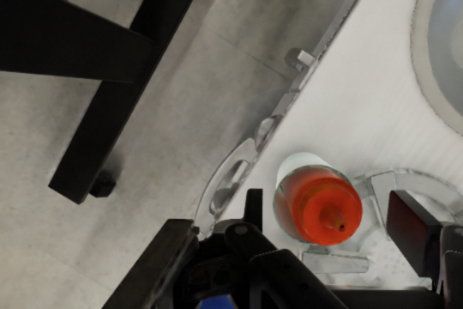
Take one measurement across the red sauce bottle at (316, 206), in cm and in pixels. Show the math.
True size: about 3.4 cm
Opposite edges: (292, 215), (357, 193)
Apparent size = sqrt((357 - 292)^2 + (215 - 193)^2) = 69 px
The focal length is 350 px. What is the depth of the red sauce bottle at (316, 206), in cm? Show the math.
Depth = focal length * true size / apparent size = 350 * 3.4 / 69 = 17.2 cm
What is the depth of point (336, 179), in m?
0.170
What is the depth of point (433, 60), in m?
0.286
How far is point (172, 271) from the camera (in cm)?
9.6
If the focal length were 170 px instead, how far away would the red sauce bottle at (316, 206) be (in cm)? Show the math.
Depth = focal length * true size / apparent size = 170 * 3.4 / 69 = 8.4 cm
